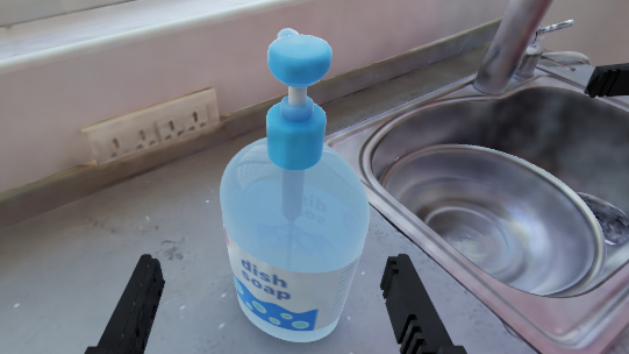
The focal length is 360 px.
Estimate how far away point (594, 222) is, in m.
0.563
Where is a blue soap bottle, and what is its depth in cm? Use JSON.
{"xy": [276, 179], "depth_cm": 21.7}
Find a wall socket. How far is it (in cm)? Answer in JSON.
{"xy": [135, 139], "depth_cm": 48.4}
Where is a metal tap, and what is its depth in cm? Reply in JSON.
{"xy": [520, 13], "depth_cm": 56.4}
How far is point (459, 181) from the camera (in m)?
0.712
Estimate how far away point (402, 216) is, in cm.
45.8
